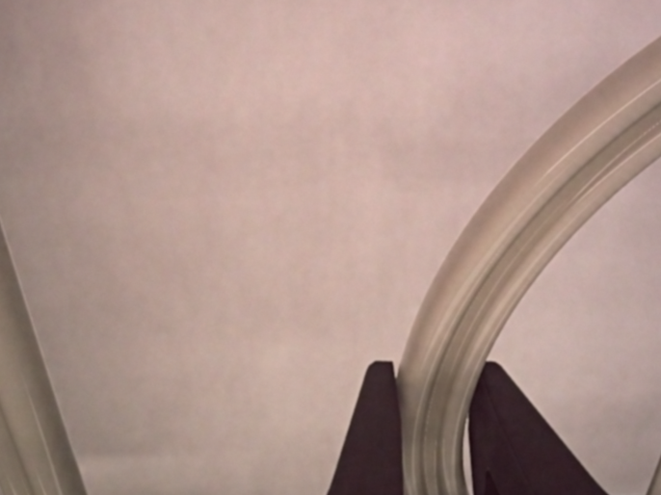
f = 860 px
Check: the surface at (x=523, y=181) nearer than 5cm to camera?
No
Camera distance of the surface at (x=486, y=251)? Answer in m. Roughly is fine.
0.10m
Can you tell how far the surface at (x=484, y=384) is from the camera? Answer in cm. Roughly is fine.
11cm
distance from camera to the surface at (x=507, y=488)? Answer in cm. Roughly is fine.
10cm
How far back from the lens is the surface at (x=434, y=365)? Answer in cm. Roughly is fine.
11cm
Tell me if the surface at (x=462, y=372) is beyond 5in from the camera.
No
